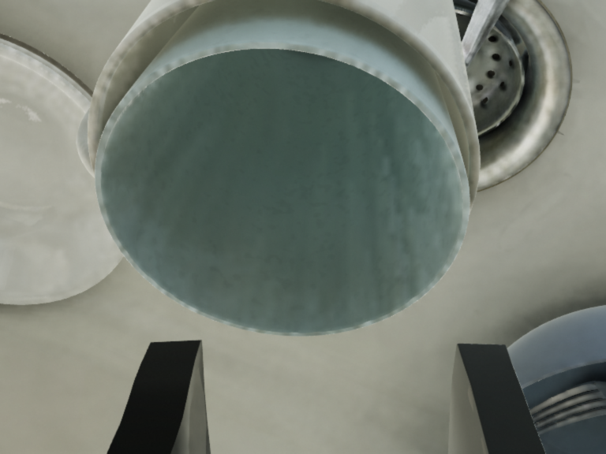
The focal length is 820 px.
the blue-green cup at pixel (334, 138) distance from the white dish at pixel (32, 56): 0.13 m
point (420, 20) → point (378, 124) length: 0.08 m
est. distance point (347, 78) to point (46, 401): 0.21 m
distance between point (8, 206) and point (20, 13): 0.10 m
